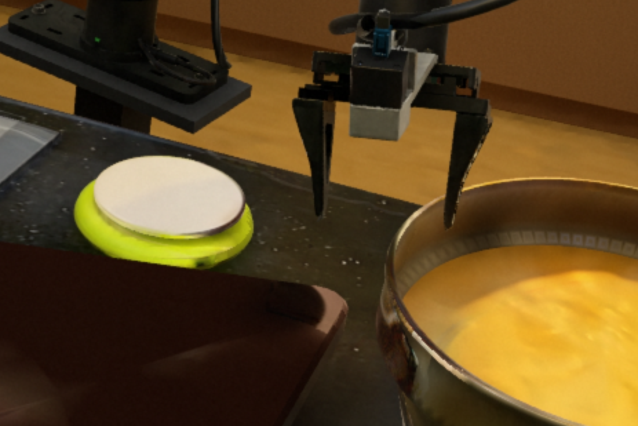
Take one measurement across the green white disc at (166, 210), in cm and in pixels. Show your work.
Real size ~ 13.5 cm
Edge pixels: (78, 198), (253, 222)
Size in pixels = sqrt((253 - 78)**2 + (222 - 198)**2) = 177 px
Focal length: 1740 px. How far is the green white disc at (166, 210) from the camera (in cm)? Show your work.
Depth = focal length * real size / size in pixels = 1740 * 13.5 / 177 = 132.7 cm
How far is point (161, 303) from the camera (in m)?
1.16
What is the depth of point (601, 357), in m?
1.12
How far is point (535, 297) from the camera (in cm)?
117.5
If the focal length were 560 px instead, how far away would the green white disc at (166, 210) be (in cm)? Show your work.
Depth = focal length * real size / size in pixels = 560 * 13.5 / 177 = 42.7 cm
